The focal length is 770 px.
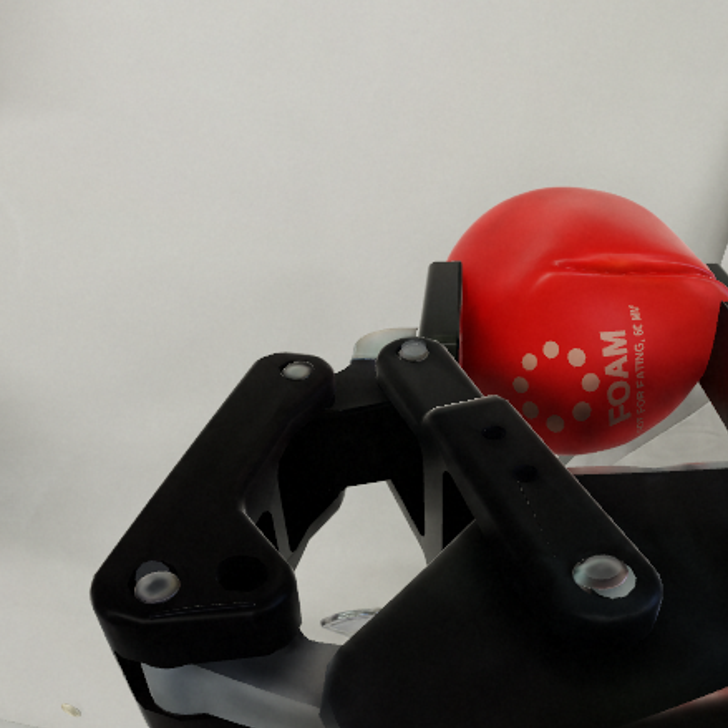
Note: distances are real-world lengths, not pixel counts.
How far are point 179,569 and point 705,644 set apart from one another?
0.188 ft

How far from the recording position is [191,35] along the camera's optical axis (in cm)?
22.9

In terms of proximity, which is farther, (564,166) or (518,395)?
(564,166)

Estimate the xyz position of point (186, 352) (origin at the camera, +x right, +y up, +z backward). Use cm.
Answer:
(-6.8, 0.4, -28.8)

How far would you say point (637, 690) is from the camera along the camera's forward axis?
68 mm

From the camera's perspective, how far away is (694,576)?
0.263 ft

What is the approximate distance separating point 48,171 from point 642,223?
207 millimetres

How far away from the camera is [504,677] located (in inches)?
2.82

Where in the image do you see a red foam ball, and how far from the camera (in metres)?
(647,307), 0.141 metres

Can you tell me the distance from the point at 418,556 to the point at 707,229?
0.600ft

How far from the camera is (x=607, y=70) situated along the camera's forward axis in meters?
0.223

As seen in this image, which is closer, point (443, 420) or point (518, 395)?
point (443, 420)

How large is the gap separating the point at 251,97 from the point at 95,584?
19.1cm

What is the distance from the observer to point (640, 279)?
0.452 ft

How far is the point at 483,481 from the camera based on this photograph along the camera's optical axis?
89mm

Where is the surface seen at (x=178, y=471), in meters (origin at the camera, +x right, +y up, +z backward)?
(-0.025, -0.014, -0.099)

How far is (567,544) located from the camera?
7.9 cm
